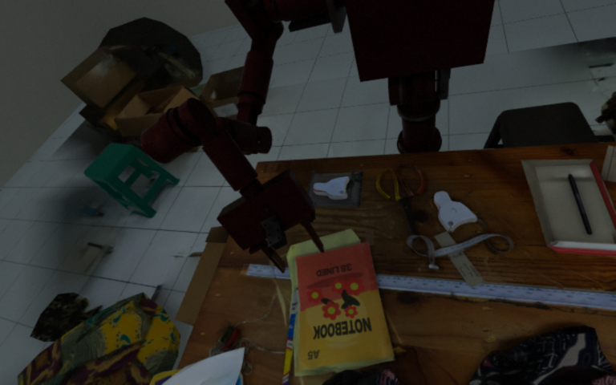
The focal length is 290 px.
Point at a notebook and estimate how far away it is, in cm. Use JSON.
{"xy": [343, 310], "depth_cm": 52.5}
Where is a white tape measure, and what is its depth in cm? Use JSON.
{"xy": [459, 213], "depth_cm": 55.3}
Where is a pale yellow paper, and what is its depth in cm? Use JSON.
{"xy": [345, 236], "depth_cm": 61.7}
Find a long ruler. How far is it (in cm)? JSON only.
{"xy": [492, 292], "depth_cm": 47.6}
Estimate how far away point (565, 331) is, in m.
0.40
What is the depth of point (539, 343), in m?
0.40
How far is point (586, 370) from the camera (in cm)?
35.7
